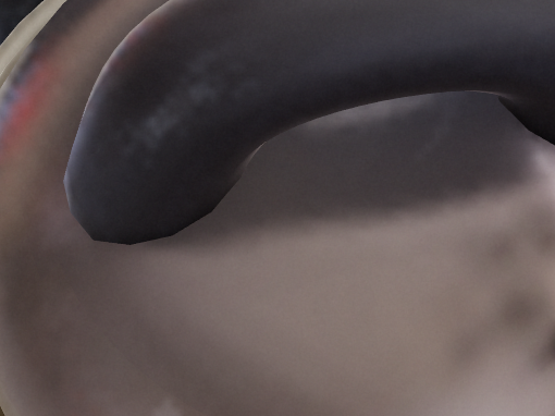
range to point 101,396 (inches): 15.8
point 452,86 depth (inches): 15.5
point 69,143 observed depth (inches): 16.3
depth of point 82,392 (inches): 15.9
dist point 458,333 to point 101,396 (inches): 1.5
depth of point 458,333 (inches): 15.6
